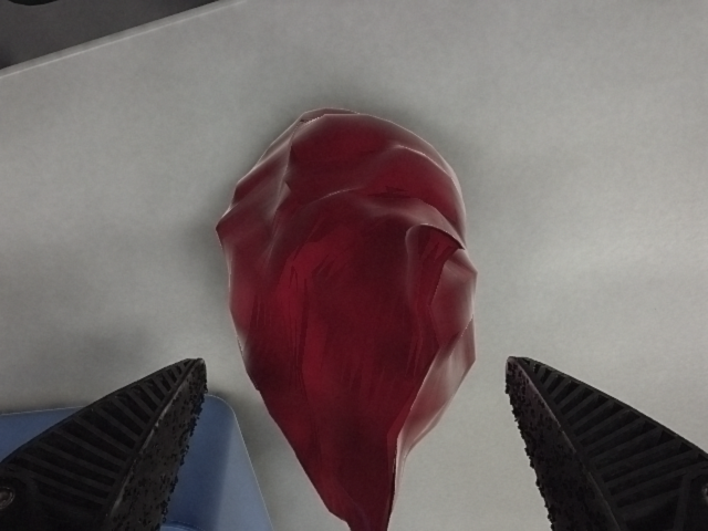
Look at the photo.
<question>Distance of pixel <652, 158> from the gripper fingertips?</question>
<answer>0.118 meters</answer>
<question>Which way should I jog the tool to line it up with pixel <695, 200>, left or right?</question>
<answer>right</answer>
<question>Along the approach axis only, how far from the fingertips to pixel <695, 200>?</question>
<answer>0.049 meters</answer>
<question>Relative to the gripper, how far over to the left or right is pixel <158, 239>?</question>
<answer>0.073 meters to the left</answer>
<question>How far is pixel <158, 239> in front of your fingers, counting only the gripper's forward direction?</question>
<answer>0.049 meters</answer>
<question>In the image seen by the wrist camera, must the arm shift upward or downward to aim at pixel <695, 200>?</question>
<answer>up</answer>
